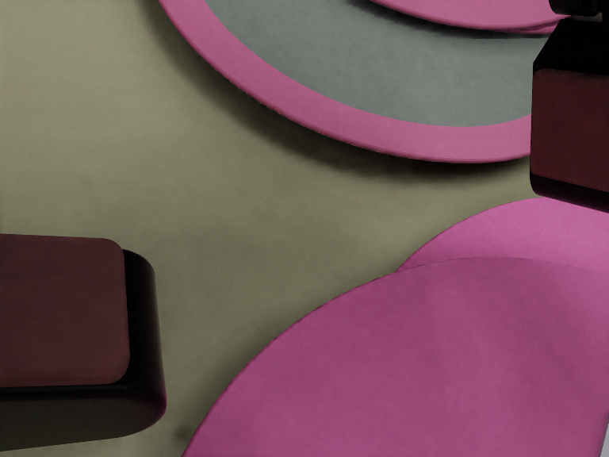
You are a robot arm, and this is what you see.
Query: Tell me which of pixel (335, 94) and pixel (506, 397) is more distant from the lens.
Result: pixel (335, 94)
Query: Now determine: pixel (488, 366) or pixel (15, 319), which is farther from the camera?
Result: pixel (488, 366)
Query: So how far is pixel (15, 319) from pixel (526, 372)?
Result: 10 centimetres
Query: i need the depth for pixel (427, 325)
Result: 14 centimetres
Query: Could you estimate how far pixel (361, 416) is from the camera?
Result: 13 centimetres
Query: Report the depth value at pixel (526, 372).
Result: 14 centimetres
